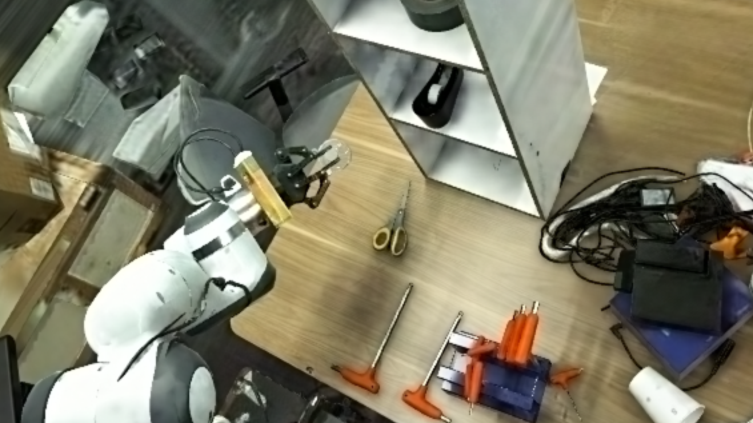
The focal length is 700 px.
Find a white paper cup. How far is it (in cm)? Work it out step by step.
Position in the image: (665, 403)
Edges: (649, 416), (678, 387)
Apparent span = sqrt((678 - 649)^2 + (416 - 387)^2) = 41 px
Real span: about 7.4 cm
Distance = focal length * real span / apparent span = 700 * 7.4 / 41 = 126.3 cm
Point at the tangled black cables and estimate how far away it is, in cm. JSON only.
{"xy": [633, 208], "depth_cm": 147.3}
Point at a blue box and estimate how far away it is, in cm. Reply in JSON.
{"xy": [692, 346], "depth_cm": 127.1}
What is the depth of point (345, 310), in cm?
160.7
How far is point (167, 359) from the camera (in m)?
0.799
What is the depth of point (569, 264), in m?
1.496
